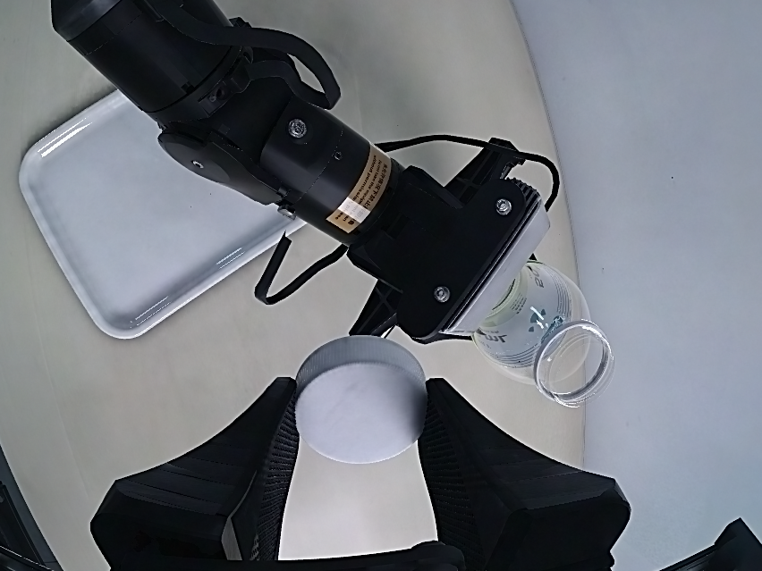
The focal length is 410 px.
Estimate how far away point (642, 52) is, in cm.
31.7
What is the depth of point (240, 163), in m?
0.172
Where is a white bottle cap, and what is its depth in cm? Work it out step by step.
Position in the image: (373, 396)
Edges: (294, 399), (428, 399)
Size in the image = 428 - 294 = 134 px
Physical size ≈ 3.7 cm
Depth = focal length × physical size / size in the image = 410 × 3.7 / 134 = 11.3 cm
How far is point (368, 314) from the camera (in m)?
0.276
